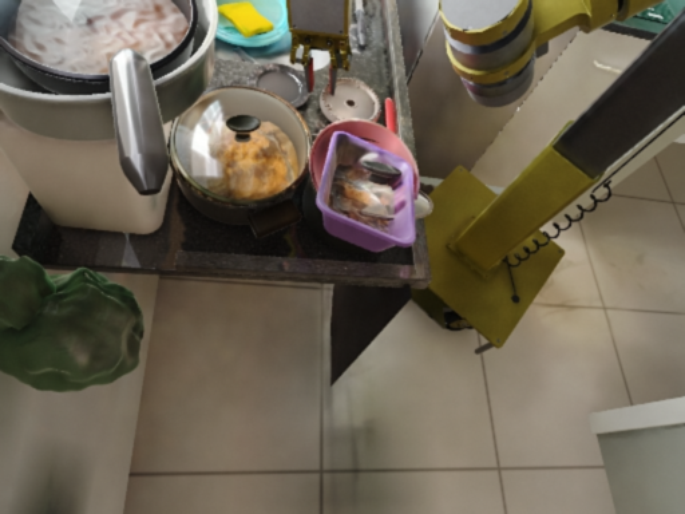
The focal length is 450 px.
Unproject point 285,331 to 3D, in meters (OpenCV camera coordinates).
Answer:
(-0.198, 0.258, 1.557)

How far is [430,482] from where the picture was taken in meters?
1.447

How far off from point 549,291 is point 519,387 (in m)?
0.458

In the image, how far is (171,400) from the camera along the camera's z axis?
4.536 ft

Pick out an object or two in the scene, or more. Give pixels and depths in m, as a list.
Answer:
- yellow sponge (237, 18): 0.964 m

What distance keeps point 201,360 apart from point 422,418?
76.5 cm

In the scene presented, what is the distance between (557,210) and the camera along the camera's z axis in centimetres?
115.6

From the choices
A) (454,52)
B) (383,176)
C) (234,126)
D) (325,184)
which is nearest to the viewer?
(454,52)

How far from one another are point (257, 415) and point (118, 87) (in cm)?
122.0

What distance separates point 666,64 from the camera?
817 mm

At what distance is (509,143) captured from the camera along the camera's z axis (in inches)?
66.45

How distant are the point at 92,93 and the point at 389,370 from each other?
133.6 centimetres

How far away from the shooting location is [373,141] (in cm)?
70.4

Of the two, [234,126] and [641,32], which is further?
[641,32]

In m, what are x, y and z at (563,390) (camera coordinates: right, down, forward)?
(0.839, 0.504, 1.698)

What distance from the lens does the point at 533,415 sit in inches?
64.00

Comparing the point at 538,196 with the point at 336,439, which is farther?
the point at 336,439

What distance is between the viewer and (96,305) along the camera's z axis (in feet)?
1.665
